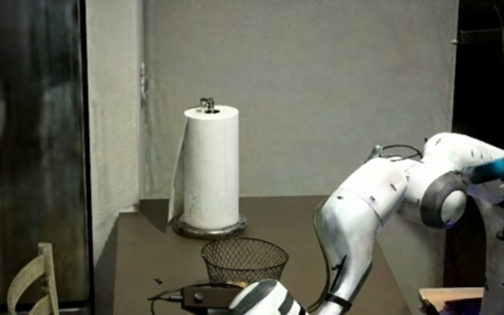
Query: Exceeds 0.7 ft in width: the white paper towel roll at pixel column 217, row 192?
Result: nope
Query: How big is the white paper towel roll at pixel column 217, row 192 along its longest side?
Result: 0.9 ft
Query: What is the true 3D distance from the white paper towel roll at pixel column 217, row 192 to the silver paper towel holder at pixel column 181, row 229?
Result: 0.4 ft
